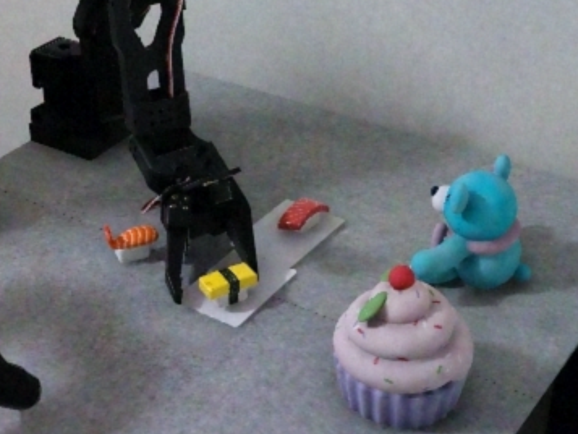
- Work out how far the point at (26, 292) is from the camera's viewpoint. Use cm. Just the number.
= 88.8
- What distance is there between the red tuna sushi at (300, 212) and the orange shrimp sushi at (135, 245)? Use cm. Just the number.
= 14.3
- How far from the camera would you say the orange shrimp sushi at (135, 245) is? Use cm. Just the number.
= 91.3
